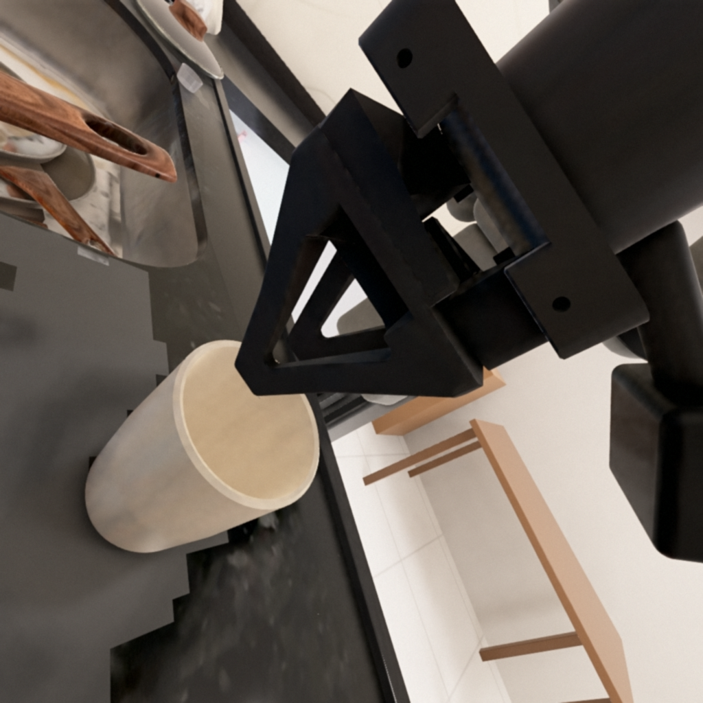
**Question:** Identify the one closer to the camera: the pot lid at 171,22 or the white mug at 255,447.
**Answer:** the white mug

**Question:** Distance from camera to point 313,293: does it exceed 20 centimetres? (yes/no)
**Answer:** no

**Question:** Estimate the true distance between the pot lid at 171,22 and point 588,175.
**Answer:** approx. 84.2 centimetres

